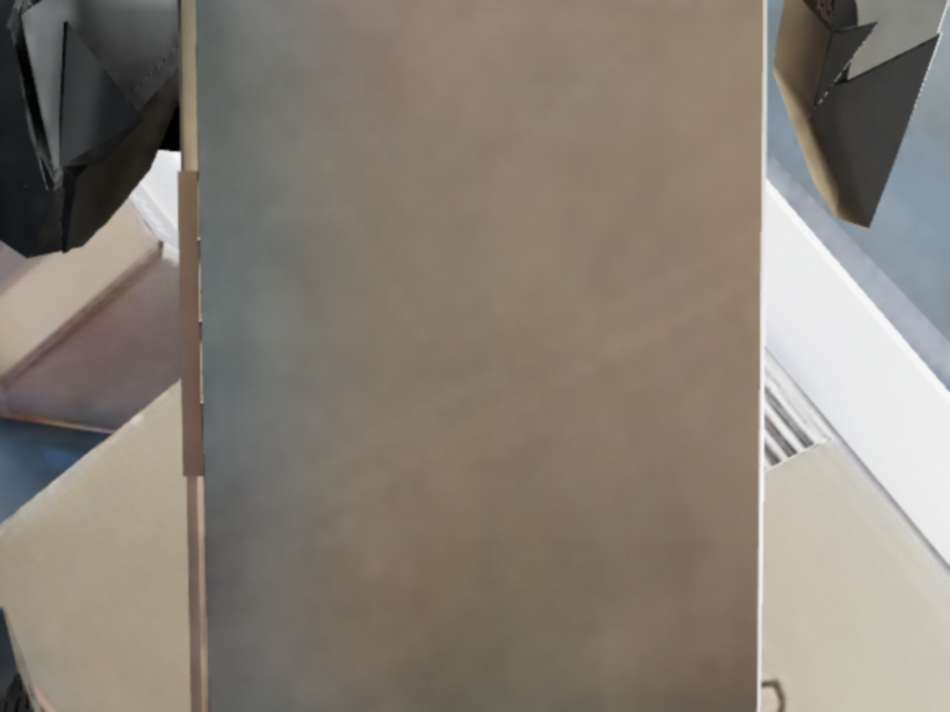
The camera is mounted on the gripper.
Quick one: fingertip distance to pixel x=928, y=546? 29.7 centimeters.
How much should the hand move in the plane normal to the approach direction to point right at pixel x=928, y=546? Right by 17.1 centimeters / down by 15.7 centimeters.
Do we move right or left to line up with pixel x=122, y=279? Left.
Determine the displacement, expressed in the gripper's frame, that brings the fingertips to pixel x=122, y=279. Left by 19.5 centimeters / down by 10.4 centimeters / forward by 30.9 centimeters.
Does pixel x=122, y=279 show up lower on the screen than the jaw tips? No.
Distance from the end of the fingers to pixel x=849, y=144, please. 7.2 centimeters.
